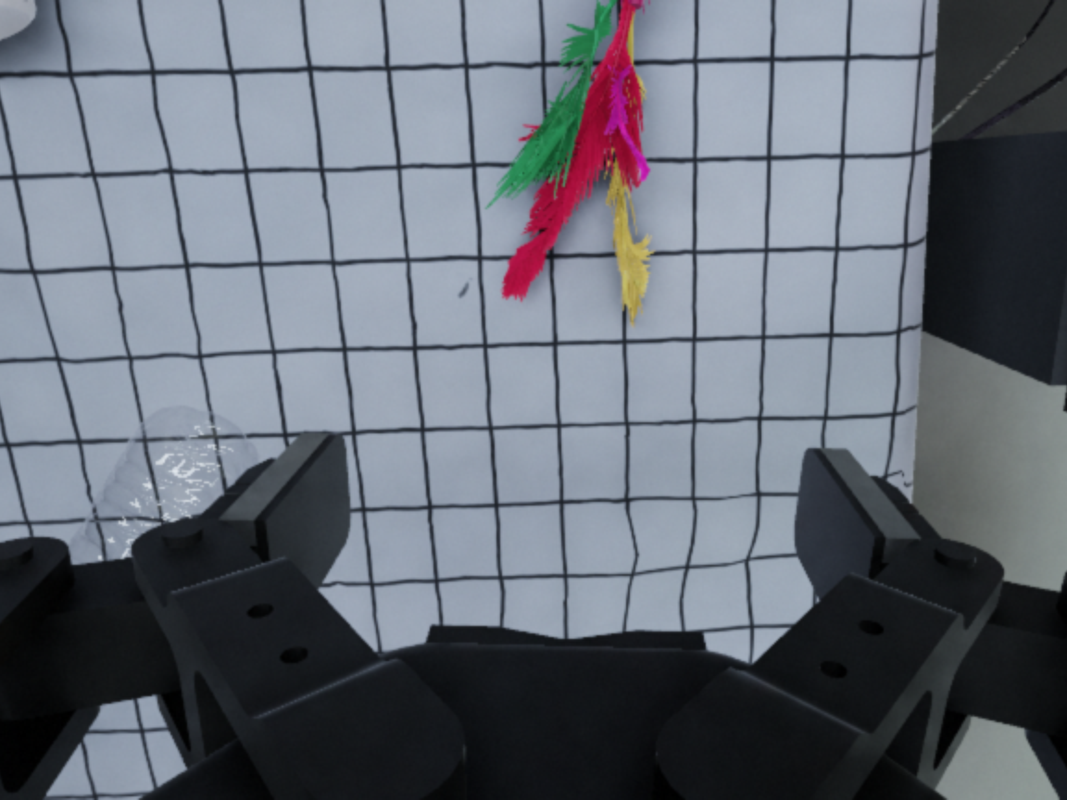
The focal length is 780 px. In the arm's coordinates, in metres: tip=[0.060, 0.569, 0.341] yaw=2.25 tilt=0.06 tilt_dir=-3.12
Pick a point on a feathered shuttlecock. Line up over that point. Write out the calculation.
Feathered shuttlecock: pixel (593, 110)
Where the gripper would land: (564, 284)
Gap right in the picture ≈ 0.012 m
Gap up in the picture ≈ 0.087 m
Picture right, in the arm's axes = (cos(yaw), sin(yaw)) = (cos(2.25), sin(2.25)) = (-0.628, 0.778)
Picture up, in the arm's axes = (-sin(yaw), cos(yaw)) = (-0.778, -0.628)
Move = gap right * picture right + gap up * picture up = 0.012 * (-0.628, 0.778) + 0.087 * (-0.778, -0.628) = (-0.075, -0.045) m
New position = tip + move = (0.060, 0.569) + (-0.075, -0.045) = (-0.015, 0.524) m
Distance to move = sqrt((-0.075)^2 + (-0.045)^2) = 0.087 m
Lined up before the move (within 0.02 m)? 0.087 >= 0.02, so no
